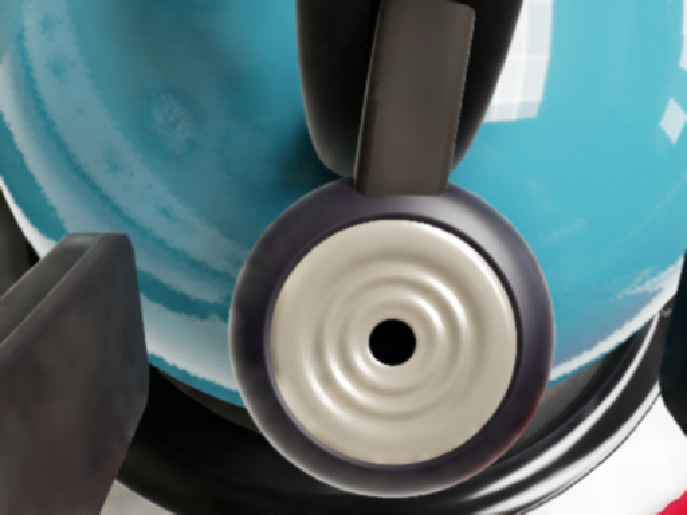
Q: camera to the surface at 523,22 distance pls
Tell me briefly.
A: 11.7 centimeters from the camera.
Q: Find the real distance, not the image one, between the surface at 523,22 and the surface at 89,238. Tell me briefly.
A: ~8.3 centimeters
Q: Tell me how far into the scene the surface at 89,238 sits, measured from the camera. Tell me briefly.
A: I'd estimate 7.1 centimeters.
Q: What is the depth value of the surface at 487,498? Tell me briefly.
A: Its depth is about 19.1 centimeters.
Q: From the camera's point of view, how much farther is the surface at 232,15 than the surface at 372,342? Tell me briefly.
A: 3.9 centimeters behind.
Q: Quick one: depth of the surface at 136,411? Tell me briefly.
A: 7.6 centimeters or so.
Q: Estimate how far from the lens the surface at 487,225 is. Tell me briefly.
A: Close to 7.5 centimeters.
